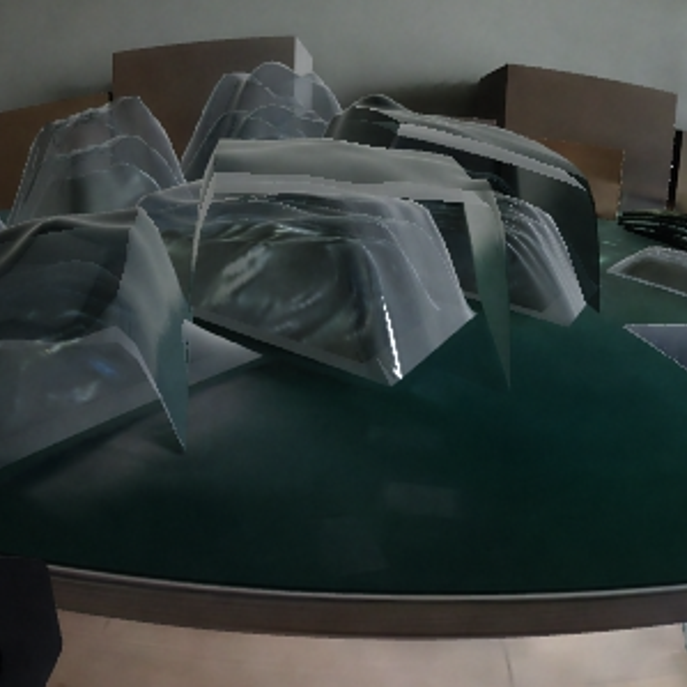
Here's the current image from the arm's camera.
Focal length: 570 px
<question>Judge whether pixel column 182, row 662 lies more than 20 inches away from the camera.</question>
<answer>yes</answer>
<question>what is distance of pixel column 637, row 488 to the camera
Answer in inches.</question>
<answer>8.7 inches, roughly.</answer>
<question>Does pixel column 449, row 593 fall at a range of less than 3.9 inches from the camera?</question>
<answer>no</answer>
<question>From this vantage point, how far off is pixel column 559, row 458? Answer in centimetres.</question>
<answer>I'd say 24.5 centimetres.</answer>
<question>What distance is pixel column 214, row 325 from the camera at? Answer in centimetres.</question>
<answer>Somewhere near 41.8 centimetres.</answer>
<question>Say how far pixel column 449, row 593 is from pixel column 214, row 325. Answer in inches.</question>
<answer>Straight line: 11.7 inches.</answer>
